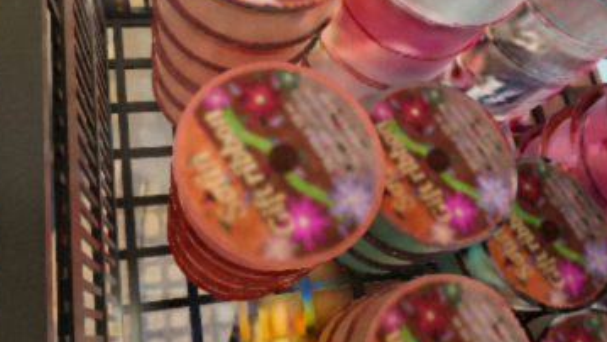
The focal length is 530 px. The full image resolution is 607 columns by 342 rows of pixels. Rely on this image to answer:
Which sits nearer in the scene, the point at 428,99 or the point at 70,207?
the point at 70,207

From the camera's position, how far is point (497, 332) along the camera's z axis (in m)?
0.27

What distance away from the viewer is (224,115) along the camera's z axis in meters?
0.23

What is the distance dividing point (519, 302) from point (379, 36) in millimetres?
182

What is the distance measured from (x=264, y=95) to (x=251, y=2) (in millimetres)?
43

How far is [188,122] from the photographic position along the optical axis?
0.748ft

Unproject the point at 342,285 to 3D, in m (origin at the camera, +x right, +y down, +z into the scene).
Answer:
(0.026, 0.076, 0.355)

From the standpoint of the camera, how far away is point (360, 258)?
0.33m

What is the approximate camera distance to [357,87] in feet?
1.09

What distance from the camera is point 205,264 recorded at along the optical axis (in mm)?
272

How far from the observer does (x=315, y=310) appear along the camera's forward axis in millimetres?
349

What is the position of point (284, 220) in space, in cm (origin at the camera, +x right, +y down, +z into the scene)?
(-0.8, 2.1, 22.6)

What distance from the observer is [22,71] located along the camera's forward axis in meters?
0.14

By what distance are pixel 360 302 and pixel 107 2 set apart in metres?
0.26

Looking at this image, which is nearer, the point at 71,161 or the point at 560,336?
the point at 71,161

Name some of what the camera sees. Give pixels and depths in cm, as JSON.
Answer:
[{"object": "black crate", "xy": [27, 314], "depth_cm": 11.9}]

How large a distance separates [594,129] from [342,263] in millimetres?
182

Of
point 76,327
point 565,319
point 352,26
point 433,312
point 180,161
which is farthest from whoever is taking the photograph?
point 565,319
